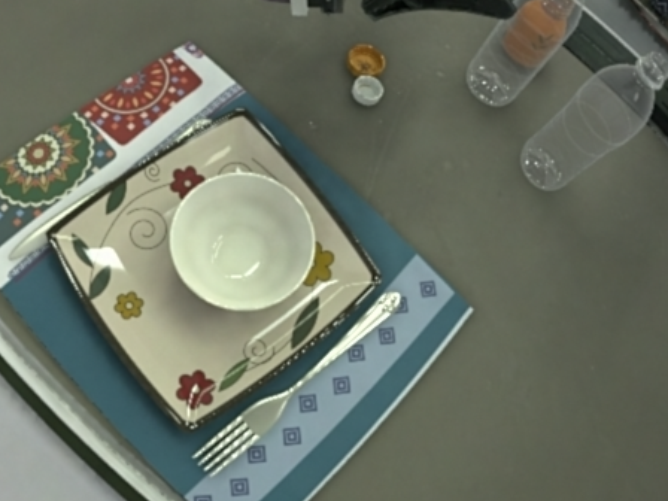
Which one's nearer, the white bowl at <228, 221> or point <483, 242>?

The white bowl at <228, 221>.

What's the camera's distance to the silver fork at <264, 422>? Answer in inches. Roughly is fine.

16 inches.

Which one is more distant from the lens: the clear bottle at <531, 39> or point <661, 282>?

Point <661, 282>.

